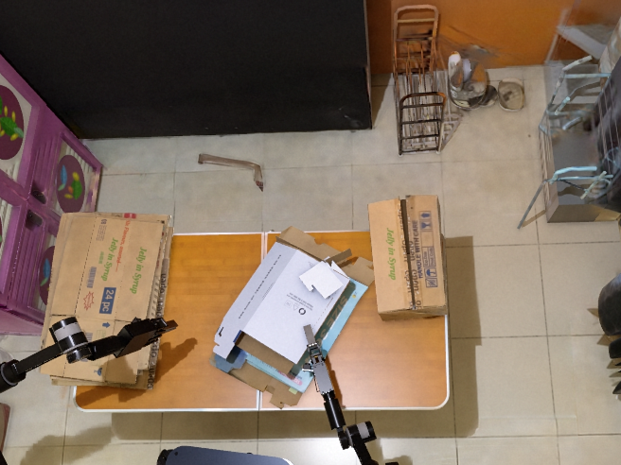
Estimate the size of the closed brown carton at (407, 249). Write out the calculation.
Real span ~ 37.5 cm
Endpoints: (403, 199), (413, 317)
Apparent span = sqrt((413 - 403)**2 + (317 - 199)**2) = 118 px
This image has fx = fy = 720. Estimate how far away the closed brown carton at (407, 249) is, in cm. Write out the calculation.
Distance from the camera = focal length * real span / apparent span = 720 * 37.5 / 118 = 228.8 cm
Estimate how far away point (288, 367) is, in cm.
218.7
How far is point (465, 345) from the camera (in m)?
2.995
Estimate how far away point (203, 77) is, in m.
2.865
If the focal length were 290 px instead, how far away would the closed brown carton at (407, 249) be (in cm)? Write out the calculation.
Distance from the camera = focal length * real span / apparent span = 290 * 37.5 / 118 = 92.2 cm
